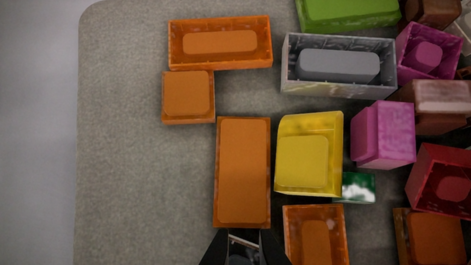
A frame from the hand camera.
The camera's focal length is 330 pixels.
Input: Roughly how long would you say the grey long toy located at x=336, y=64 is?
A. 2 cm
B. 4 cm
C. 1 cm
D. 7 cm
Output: D. 7 cm
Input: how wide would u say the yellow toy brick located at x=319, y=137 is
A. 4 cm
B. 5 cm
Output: A. 4 cm
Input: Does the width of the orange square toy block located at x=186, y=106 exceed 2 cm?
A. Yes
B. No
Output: A. Yes
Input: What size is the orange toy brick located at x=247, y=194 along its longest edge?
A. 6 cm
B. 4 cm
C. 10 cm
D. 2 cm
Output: A. 6 cm
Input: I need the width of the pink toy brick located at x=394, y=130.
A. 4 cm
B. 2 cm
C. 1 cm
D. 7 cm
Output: A. 4 cm
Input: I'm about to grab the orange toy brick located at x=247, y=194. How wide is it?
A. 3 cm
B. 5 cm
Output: A. 3 cm
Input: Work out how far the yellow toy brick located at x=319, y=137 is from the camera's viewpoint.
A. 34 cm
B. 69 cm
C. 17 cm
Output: C. 17 cm
